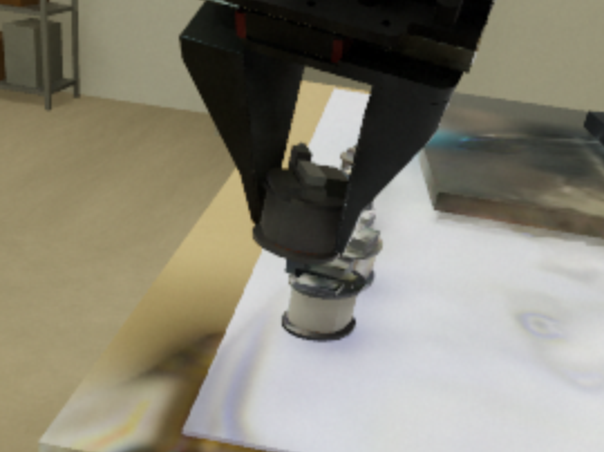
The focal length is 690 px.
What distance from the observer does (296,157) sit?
26.2 centimetres

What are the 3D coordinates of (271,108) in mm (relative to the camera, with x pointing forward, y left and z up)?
(239, 11, 38)

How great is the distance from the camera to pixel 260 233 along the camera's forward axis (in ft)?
0.851

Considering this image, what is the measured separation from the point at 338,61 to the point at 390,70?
0.045 ft

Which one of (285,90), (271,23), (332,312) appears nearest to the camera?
(271,23)

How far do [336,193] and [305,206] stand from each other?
0.053ft

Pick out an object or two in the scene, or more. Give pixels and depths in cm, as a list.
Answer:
- metallic spool (305, 198): 24.3 cm

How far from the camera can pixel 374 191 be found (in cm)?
22.5

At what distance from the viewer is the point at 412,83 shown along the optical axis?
0.189 meters

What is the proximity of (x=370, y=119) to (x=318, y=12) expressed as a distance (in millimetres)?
33

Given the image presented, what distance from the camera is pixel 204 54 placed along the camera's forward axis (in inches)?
8.20

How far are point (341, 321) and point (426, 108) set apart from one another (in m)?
0.131

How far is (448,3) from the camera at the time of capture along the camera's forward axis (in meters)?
0.180

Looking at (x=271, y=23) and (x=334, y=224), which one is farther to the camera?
(x=334, y=224)

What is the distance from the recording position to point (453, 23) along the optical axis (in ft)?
0.604

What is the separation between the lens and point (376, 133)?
0.206 meters

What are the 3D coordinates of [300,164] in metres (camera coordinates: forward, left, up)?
(0.256, 0.001, 0.021)

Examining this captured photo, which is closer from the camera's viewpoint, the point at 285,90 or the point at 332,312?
the point at 285,90
